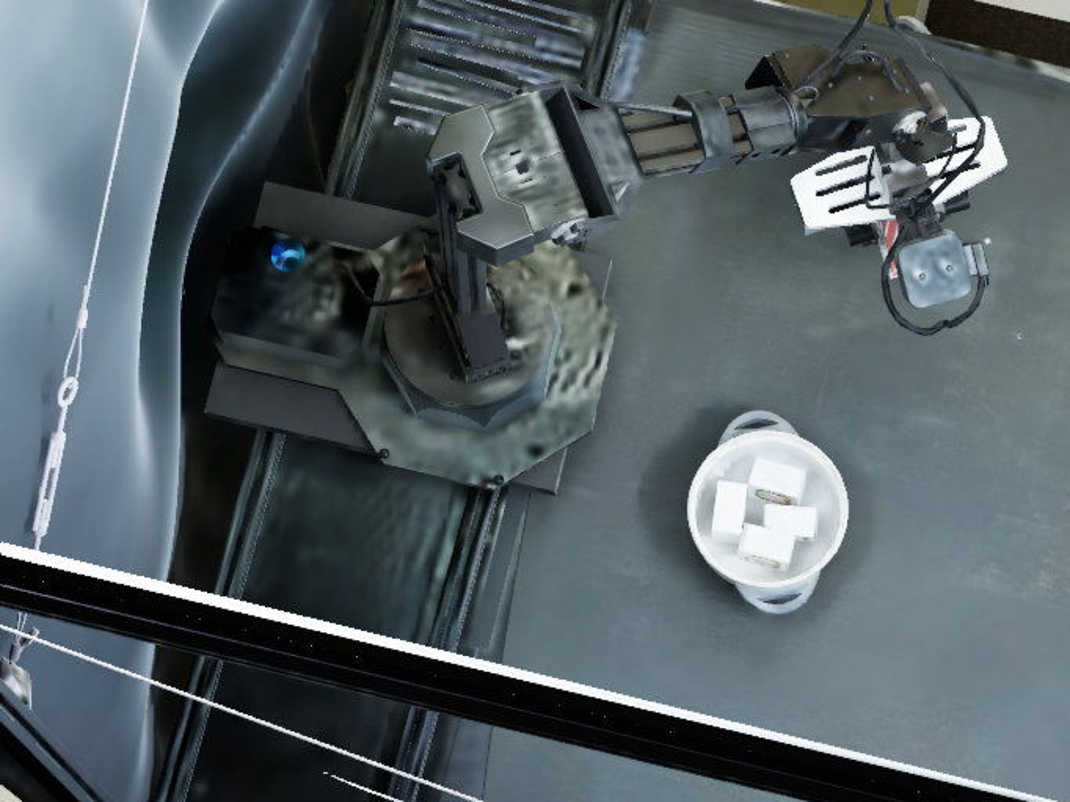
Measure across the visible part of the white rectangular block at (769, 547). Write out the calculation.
Real size ≈ 3.9 cm
Edges: (740, 541), (792, 553)
Size in pixels = sqrt((792 - 740)^2 + (553 - 541)^2) = 53 px
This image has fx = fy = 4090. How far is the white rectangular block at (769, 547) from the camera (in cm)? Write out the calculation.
Depth = focal length * real size / size in pixels = 4090 * 3.9 / 53 = 301.0 cm
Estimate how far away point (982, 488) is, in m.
3.067
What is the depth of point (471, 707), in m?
1.736
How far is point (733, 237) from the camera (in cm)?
311.3
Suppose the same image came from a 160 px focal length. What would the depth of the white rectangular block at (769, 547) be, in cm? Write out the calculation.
Depth = focal length * real size / size in pixels = 160 * 3.9 / 53 = 11.8 cm
